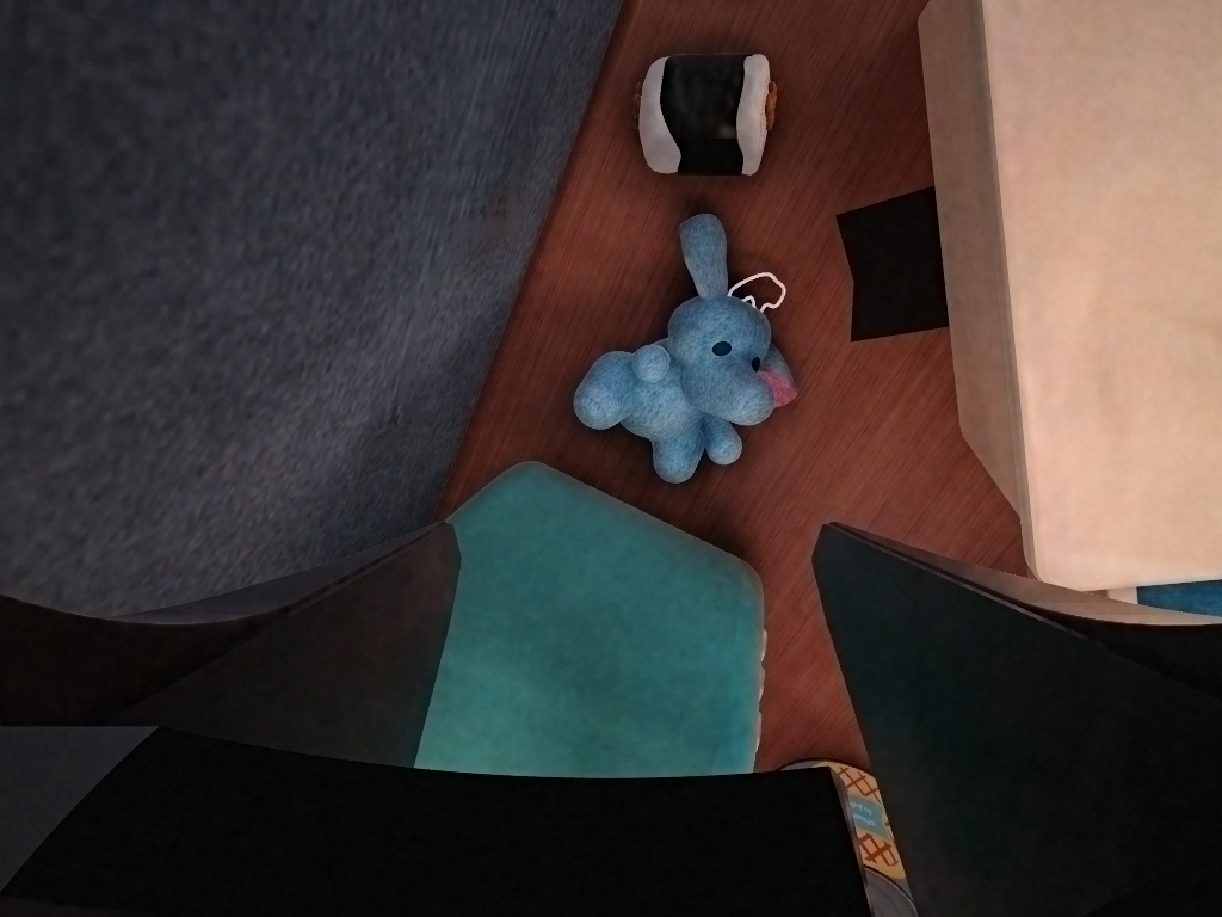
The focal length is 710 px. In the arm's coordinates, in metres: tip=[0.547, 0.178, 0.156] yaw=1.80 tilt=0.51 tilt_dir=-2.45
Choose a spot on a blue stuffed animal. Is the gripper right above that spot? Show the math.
Blue stuffed animal: at (629, 389)
Spot straight below the gripper: (702, 403)
Offset right in the picture ~ -0.024 m
Offset up in the picture ~ 0.004 m
Picture right, in the arm's axes = (cos(yaw), sin(yaw)) = (cos(1.80), sin(1.80)) = (-0.227, 0.974)
Picture up, in the arm's axes = (-sin(yaw), cos(yaw)) = (-0.974, -0.227)
Move = offset right * picture right + offset up * picture up = -0.024 * (-0.227, 0.974) + 0.004 * (-0.974, -0.227) = (0.002, -0.024) m
Target = tip + move = (0.547, 0.178) + (0.002, -0.024) = (0.549, 0.154) m
Length of the move = sqrt(0.002**2 + (-0.024)**2) = 0.024 m
Lined up (within 0.02 m)? 0.024 >= 0.02, so no
